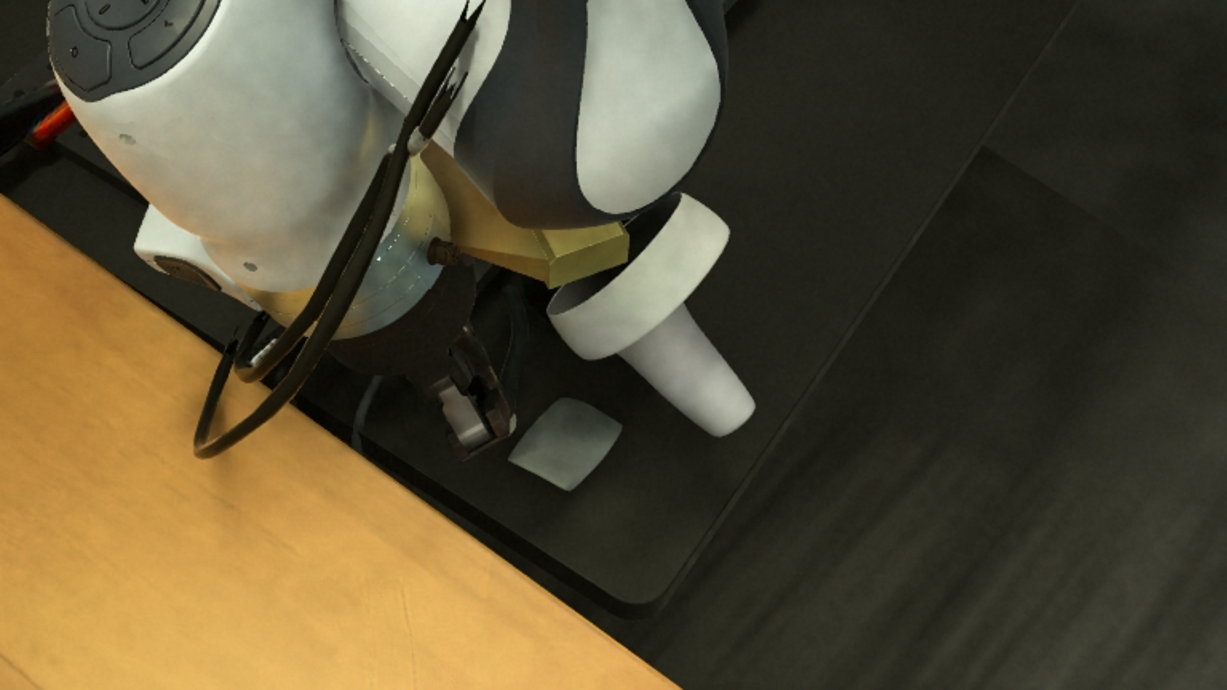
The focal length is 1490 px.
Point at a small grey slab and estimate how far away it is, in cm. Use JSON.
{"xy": [566, 441], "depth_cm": 77.5}
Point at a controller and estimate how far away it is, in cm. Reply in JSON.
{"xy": [690, 237], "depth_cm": 66.1}
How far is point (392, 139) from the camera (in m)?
0.553
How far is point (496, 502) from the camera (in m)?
0.757
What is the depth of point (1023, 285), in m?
1.749
